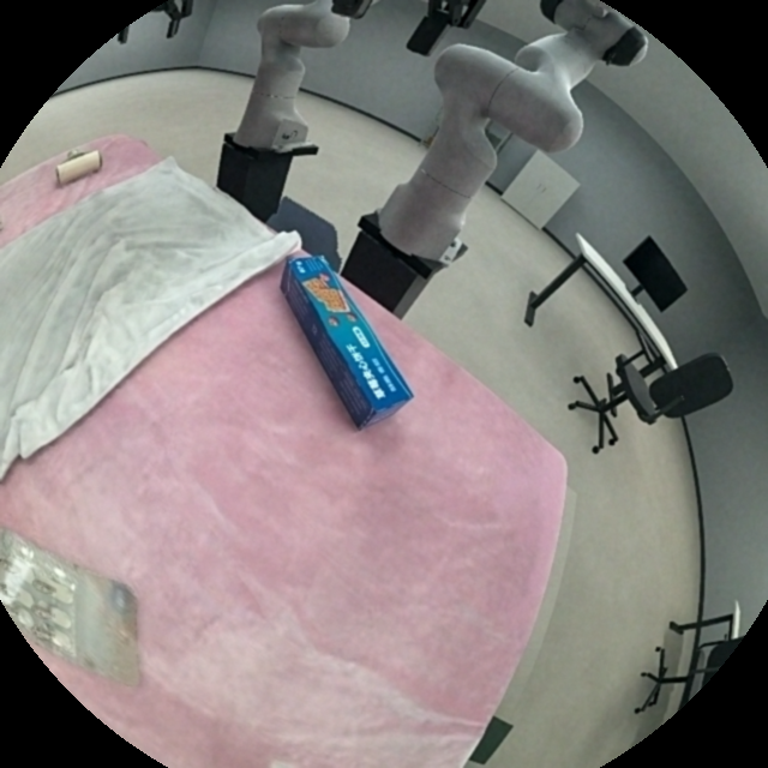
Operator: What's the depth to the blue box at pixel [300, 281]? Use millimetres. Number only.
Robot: 318
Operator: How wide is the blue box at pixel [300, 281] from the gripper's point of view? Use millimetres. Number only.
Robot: 68
